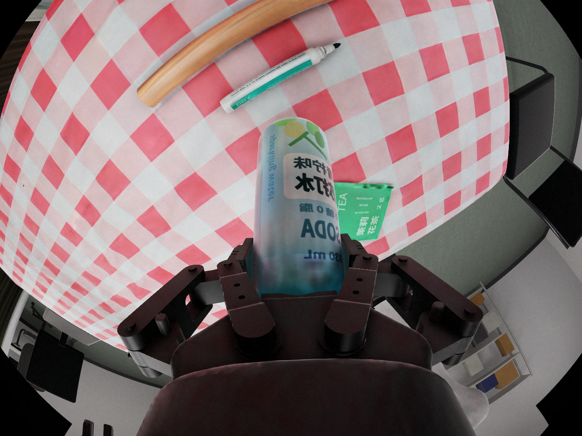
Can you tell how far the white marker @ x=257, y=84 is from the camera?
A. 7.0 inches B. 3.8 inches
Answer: A
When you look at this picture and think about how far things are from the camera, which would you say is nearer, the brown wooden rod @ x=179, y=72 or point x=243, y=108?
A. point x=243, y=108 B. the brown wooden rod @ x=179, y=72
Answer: B
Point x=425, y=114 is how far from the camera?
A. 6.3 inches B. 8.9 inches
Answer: B
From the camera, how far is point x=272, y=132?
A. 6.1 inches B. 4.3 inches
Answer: A
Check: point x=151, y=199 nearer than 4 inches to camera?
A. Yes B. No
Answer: B
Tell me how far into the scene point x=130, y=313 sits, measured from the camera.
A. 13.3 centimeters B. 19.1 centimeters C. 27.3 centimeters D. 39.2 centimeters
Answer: D
